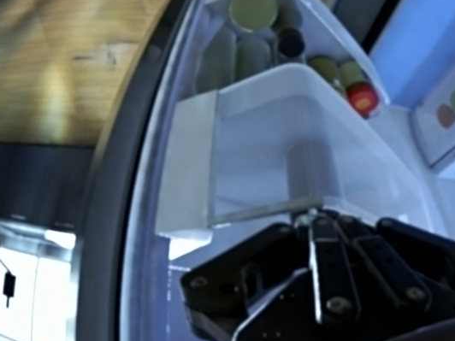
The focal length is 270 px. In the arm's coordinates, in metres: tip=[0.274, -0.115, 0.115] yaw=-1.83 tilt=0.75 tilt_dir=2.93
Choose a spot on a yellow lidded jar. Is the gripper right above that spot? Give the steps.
Yellow lidded jar: at (255, 2)
Spot straight below the gripper: (303, 114)
Offset right in the image ≈ -0.035 m
Offset up in the image ≈ 0.030 m
Image right, in the arm's axes = (cos(yaw), sin(yaw)) = (cos(-1.83), sin(-1.83)) = (-0.256, -0.967)
Image up, in the arm's axes = (-sin(yaw), cos(yaw)) = (0.967, -0.256)
Move = offset right * image right + offset up * image up = -0.035 * (-0.256, -0.967) + 0.030 * (0.967, -0.256) = (0.038, 0.026) m
Target = tip + move = (0.274, -0.115) + (0.038, 0.026) = (0.312, -0.089) m
Distance to move = sqrt(0.038^2 + 0.026^2) = 0.046 m
Lined up (within 0.02 m)? 0.046 >= 0.02, so no
